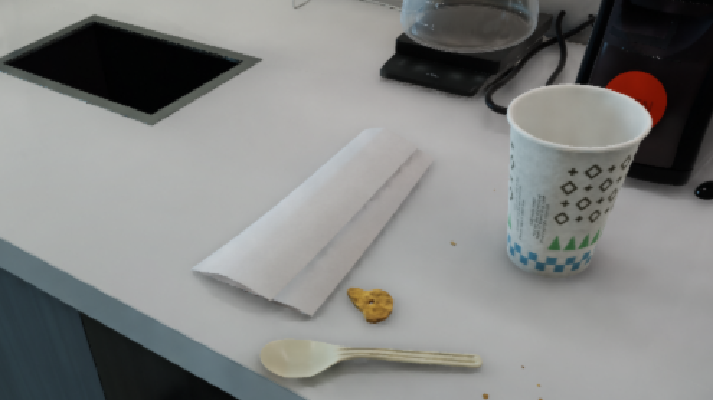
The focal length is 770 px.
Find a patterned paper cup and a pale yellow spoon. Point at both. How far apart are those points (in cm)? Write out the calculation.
Patterned paper cup: pixel (569, 190), depth ≈ 50.2 cm
Pale yellow spoon: pixel (288, 354), depth ≈ 51.8 cm
Gap across the image ≈ 21.2 cm
Depth gap = 51.8 - 50.2 = 1.6 cm
Distance = sqrt(gap across the image^2 + depth gap^2) = sqrt(21.2^2 + 1.6^2) = 21.3 cm
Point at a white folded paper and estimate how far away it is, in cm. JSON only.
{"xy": [382, 166], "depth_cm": 65.6}
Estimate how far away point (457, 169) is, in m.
0.678
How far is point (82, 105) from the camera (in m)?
0.820
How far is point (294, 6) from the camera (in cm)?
97.7
